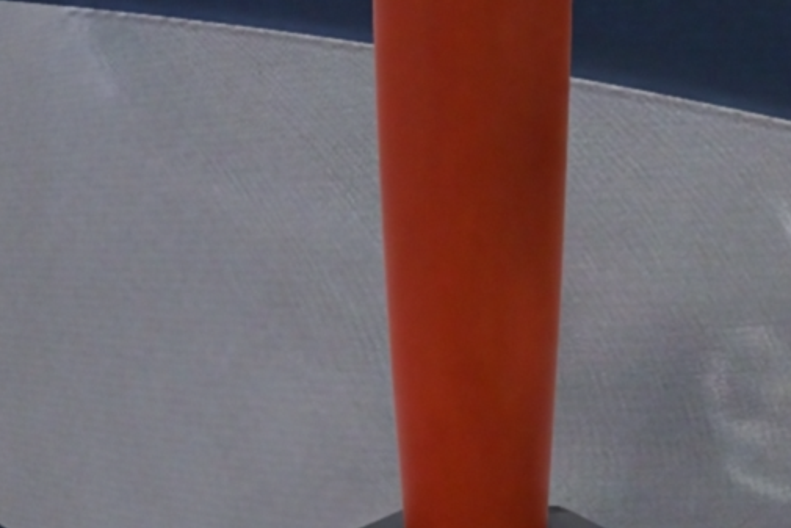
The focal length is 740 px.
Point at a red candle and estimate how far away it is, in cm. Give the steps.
Pixel: (481, 411)
Edges: (380, 192), (565, 192)
Size in the image = 565 - 380 = 185 px
Real size ≈ 1.1 cm
Distance from the camera = focal length × real size / size in the image = 740 × 1.1 / 185 = 4.4 cm
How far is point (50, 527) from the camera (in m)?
0.212
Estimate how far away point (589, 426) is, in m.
0.192
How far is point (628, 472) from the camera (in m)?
0.188
